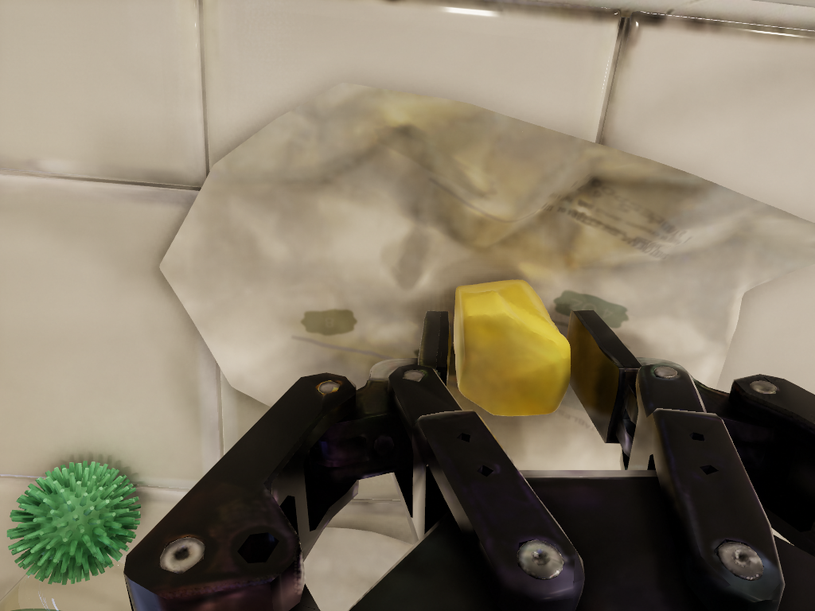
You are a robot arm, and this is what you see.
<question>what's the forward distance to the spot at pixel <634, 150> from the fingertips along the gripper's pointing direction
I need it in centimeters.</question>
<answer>1.2 cm</answer>
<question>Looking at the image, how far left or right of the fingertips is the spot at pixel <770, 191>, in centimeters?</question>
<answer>right by 7.8 cm</answer>
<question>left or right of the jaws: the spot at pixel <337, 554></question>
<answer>left</answer>
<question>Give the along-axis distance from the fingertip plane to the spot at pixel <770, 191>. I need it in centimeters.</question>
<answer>1.3 cm</answer>
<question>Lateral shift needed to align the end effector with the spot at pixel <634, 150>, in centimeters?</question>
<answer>right by 3.5 cm</answer>
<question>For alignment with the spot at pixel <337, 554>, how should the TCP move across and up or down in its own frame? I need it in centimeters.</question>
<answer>left by 5.6 cm; down by 9.3 cm</answer>
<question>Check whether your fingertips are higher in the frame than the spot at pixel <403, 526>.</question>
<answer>yes</answer>
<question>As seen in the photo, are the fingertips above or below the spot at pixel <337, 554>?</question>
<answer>above</answer>
